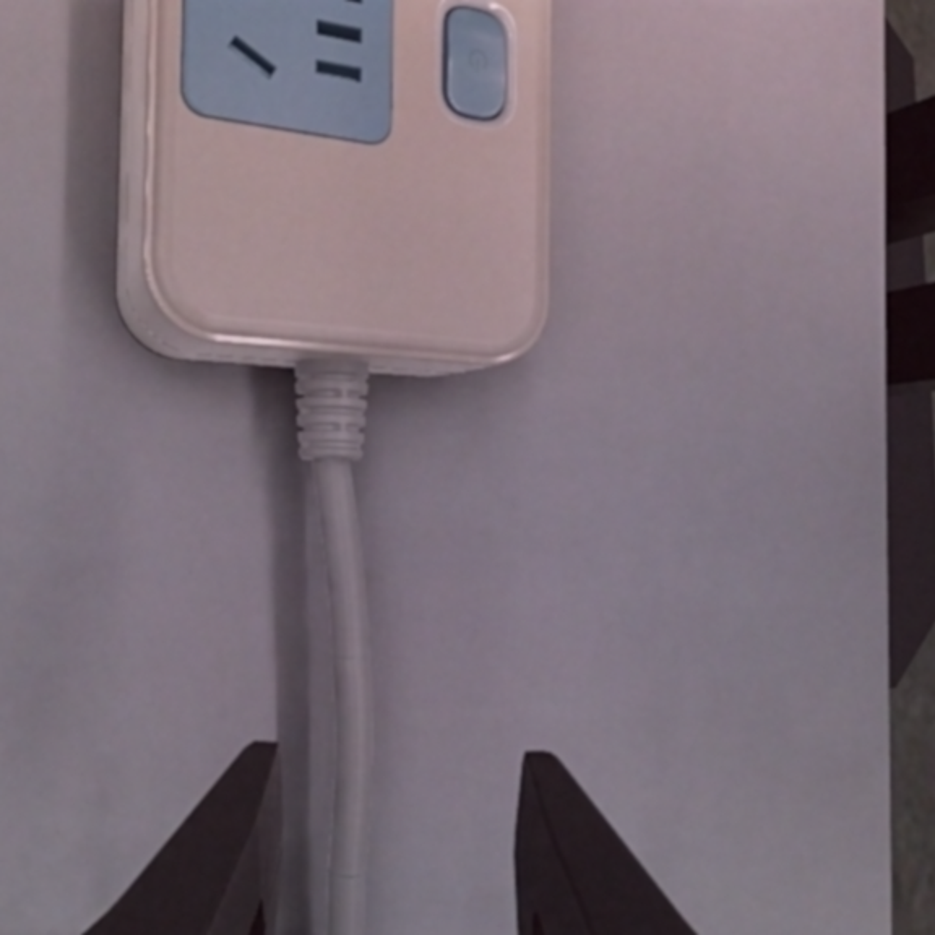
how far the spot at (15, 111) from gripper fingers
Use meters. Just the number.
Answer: 0.130
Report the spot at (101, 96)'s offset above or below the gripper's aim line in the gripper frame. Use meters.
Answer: up 0.050
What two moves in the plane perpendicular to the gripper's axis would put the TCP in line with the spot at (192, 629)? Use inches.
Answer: left 1.4, then down 1.3
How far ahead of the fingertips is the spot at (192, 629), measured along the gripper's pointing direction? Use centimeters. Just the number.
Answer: 6.8
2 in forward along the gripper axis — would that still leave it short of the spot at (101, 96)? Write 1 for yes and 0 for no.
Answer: 1
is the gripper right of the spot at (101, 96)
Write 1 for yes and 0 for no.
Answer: 1
